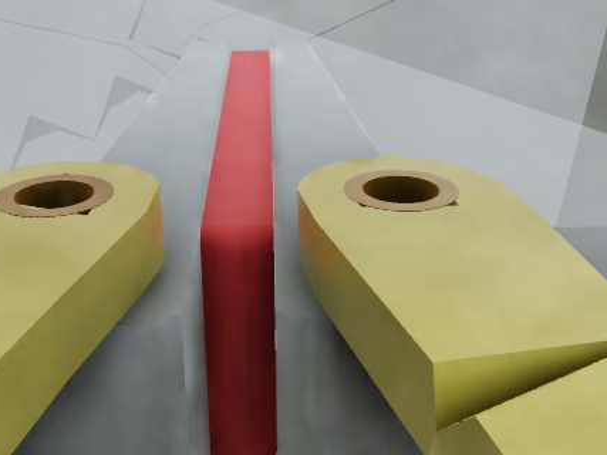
Q1. Find the depth of the surface at <326, 101>. Report lengths in inches. Round it. Digits only.
A1. 3

Q2. How far away from the viewer does the surface at <339, 141> sit? Report lengths in inches. Round it. Digits only.
A2. 3

Q3. which of the surface at <307, 95> and the surface at <195, 218> does the camera see from farther away
A3. surface at <307, 95>

Q4. The surface at <604, 74> is how far from the camera? Report lengths in inches. Round it. Digits only.
A4. 6

Q5. Along the viewing direction, how far away is the surface at <236, 71>? Report lengths in inches. Round it. Digits only.
A5. 4

Q6. Tell me the distance between the camera and the surface at <120, 175>. Report lengths in inches. Round it. Digits only.
A6. 2

